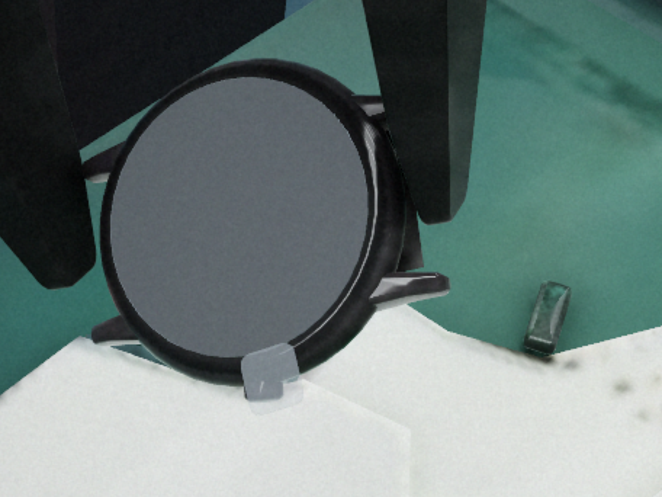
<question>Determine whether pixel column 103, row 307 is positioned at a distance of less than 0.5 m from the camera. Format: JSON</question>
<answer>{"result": true}</answer>
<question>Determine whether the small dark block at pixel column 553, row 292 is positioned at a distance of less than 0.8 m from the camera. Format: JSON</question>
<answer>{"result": true}</answer>
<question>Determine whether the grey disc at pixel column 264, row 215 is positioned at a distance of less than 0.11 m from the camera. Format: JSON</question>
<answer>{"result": false}</answer>
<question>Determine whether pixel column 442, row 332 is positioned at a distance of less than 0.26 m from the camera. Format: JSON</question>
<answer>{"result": false}</answer>
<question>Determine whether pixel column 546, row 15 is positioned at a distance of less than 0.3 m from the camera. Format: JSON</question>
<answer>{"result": false}</answer>
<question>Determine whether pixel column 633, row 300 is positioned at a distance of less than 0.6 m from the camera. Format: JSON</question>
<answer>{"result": true}</answer>
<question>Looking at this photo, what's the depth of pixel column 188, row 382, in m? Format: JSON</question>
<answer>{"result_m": 0.359}</answer>
